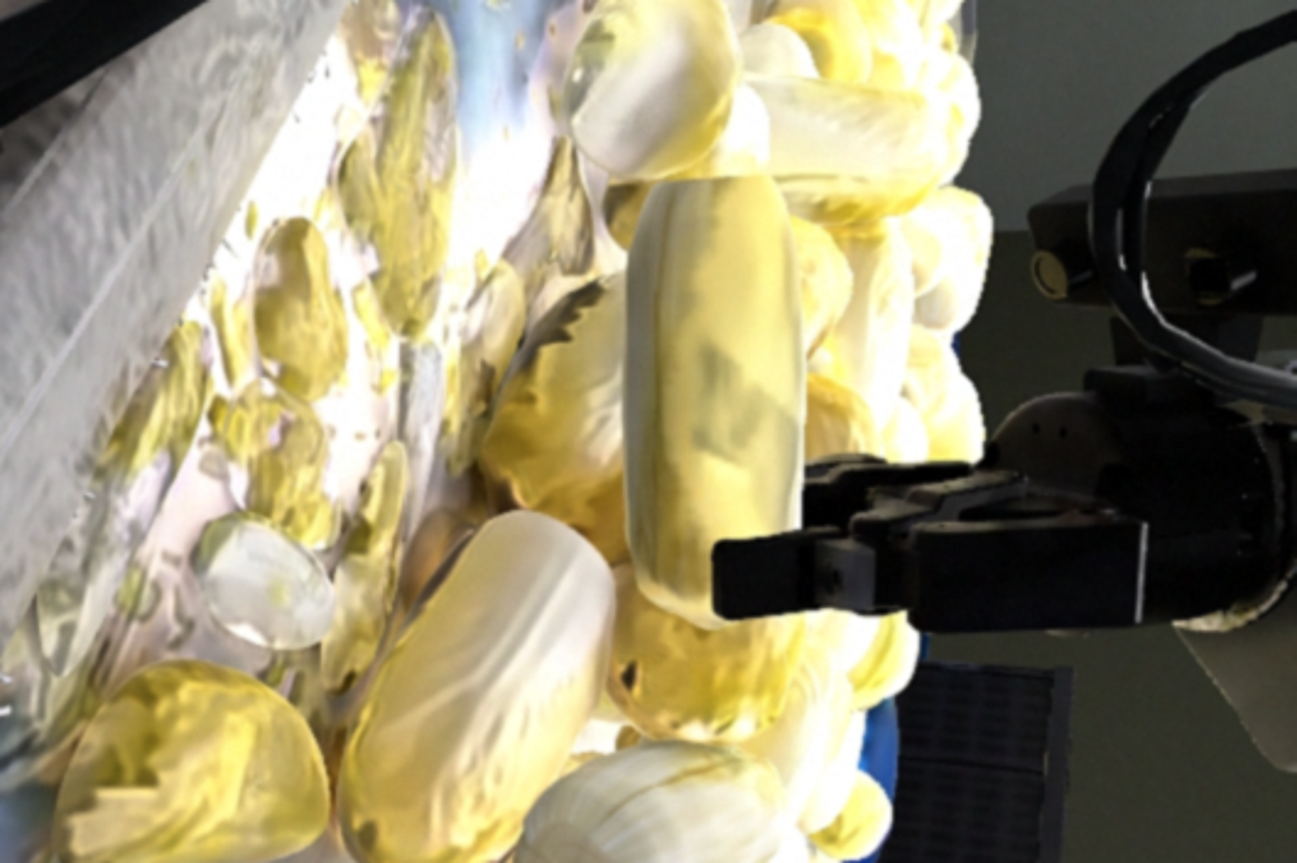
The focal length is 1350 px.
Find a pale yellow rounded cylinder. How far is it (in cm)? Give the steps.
Position in the image: (717, 283)
Edges: (713, 176), (713, 630)
Apparent size = 630 - 176 = 454 px
Physical size ~ 12.0 cm
Depth = focal length * physical size / apparent size = 1350 * 12.0 / 454 = 35.7 cm
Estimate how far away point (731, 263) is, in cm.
33.9
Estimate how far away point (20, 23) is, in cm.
10.1
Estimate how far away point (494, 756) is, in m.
0.414
